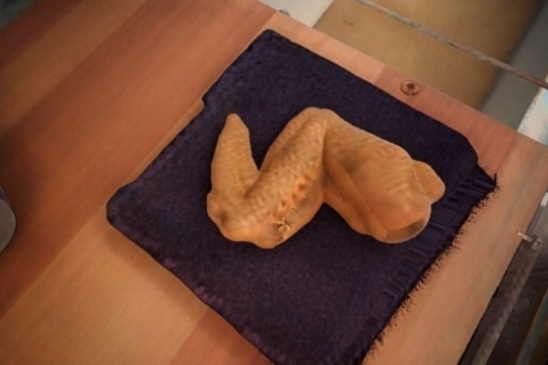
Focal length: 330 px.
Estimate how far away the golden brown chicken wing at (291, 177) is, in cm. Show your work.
True span ≈ 6.6 cm
Edge pixels: (211, 181), (434, 172)
Span in pixels = √((434 - 211)² + (181 - 172)²) = 223 px
Distance = focal length · true span / span in pixels = 330 · 6.6 / 223 = 9.8 cm
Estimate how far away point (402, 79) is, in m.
0.145
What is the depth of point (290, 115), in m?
0.127
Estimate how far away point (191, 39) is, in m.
0.158
